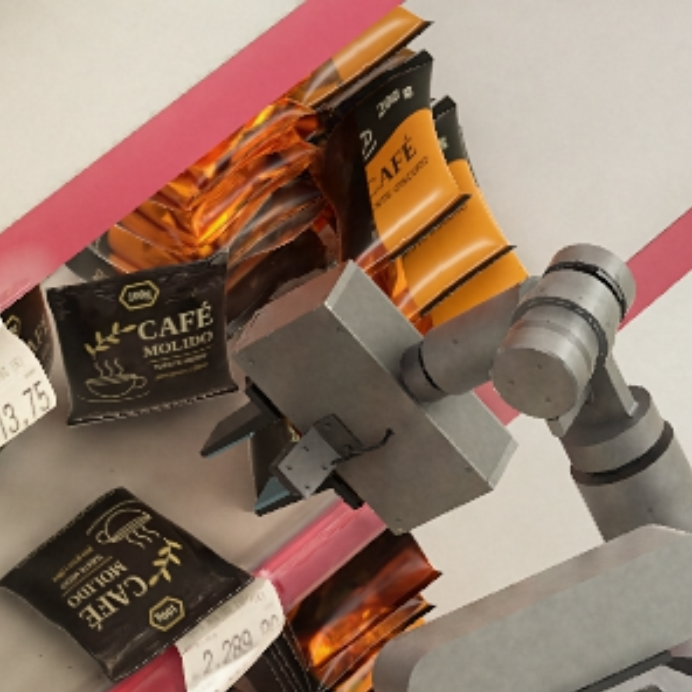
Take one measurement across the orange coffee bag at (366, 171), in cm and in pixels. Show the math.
Physical span ≈ 8.0 cm
Edge pixels: (320, 187), (439, 147)
Span in the image = √((439 - 320)² + (187 - 147)²) = 126 px
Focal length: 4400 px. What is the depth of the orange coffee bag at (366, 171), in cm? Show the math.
Depth = focal length · physical span / span in the image = 4400 · 8.0 / 126 = 279.4 cm
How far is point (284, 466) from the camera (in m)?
2.556
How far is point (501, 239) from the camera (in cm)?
281.5
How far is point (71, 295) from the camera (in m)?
2.728
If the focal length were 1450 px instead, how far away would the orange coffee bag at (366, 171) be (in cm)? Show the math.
Depth = focal length · physical span / span in the image = 1450 · 8.0 / 126 = 92.1 cm
